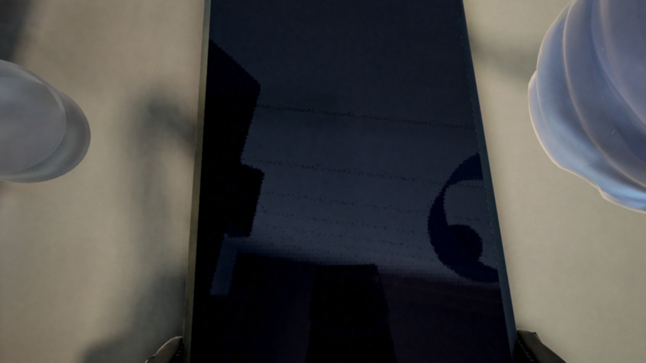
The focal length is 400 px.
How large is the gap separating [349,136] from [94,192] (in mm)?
81

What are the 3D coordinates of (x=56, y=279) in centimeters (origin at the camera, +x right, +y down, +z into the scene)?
(-7.8, 2.9, 11.8)

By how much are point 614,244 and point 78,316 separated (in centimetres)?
15.2

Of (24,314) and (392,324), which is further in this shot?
(24,314)

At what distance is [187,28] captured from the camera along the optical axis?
0.444 feet

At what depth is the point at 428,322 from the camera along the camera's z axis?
90 millimetres

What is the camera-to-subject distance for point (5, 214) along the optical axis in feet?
0.406

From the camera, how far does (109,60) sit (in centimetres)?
13.4

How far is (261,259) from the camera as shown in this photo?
0.096 meters

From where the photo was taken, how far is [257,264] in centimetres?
9.6

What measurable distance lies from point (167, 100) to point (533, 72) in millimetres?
115

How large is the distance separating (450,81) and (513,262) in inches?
2.07

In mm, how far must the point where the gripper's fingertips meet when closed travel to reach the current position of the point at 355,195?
38

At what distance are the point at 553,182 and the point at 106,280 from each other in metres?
0.132

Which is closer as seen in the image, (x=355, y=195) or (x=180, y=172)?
(x=355, y=195)

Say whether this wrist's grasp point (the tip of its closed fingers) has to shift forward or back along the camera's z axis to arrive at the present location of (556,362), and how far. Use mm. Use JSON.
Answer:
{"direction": "back", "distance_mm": 17}

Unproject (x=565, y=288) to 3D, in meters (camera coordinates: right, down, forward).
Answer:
(0.066, 0.029, 0.109)

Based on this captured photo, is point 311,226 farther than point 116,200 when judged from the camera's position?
No

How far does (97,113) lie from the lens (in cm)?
13.0

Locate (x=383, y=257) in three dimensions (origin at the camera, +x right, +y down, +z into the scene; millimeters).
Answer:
(14, 18, 95)

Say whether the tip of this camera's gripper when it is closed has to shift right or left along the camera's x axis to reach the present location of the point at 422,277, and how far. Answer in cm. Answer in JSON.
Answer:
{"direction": "right", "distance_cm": 1.7}

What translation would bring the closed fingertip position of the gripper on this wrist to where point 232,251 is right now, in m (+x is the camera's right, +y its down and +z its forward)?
(-0.028, -0.024, 0.000)

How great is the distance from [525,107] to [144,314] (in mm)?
127

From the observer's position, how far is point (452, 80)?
0.107m

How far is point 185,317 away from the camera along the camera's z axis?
9.4cm
